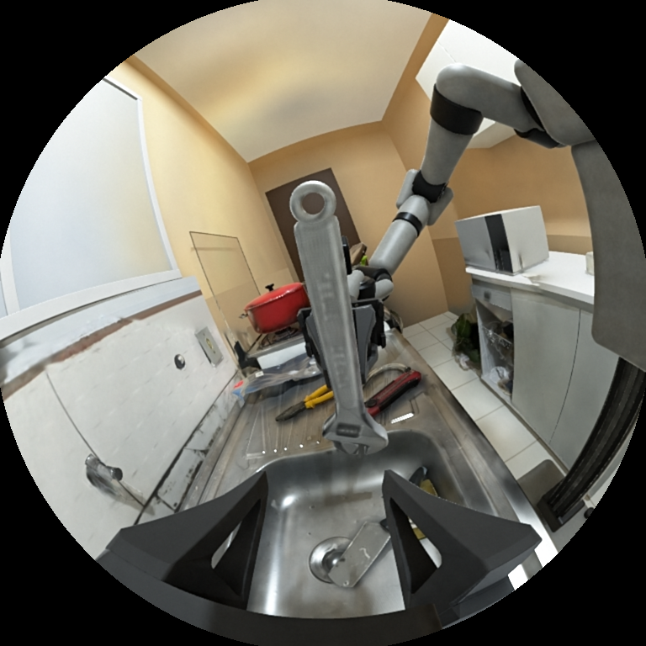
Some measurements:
what's the forward distance to the silver adjustable wrench at (328, 315) from the fingertips along the gripper's axis
7.8 cm.
If I want the jaws centered on the silver adjustable wrench at (328, 315) vertically in the wrist view, how far up or down do I go?
Up 7.6 cm.
In the direction the gripper is pointing, how far off is point (147, 426)?
22.5 cm.
For the fingers to point straight at point (316, 502), how much horizontal and vertical travel is needed?
Left 1.4 cm and down 30.0 cm.
Is point (351, 542) to the gripper's left or to its right?
Right.
do i go right to grab point (147, 426)? (yes/no)
No.
How far does the hand need to go straight ahead to be even with point (351, 542)?
12.8 cm.
